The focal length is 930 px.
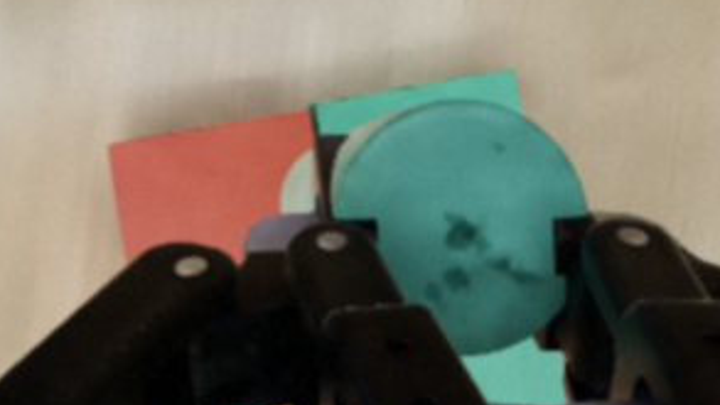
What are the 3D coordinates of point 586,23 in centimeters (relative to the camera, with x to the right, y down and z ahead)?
(9.2, -7.4, 38.3)

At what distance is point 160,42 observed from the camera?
363 mm

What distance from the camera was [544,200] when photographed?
0.138 metres

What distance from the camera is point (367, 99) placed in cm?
33.7

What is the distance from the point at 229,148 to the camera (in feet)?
1.092

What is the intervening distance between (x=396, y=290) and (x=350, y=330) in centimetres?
1.6

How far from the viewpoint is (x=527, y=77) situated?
38.2 centimetres

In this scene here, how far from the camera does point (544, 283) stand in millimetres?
138

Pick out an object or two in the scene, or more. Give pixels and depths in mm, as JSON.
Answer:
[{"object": "green cylinder block", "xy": [487, 187], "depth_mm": 137}]

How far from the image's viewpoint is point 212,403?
118 mm

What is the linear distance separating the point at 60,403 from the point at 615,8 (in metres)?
0.338

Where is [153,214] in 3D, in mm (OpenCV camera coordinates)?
(-75, 4, 332)

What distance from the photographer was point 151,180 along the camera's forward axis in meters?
0.330
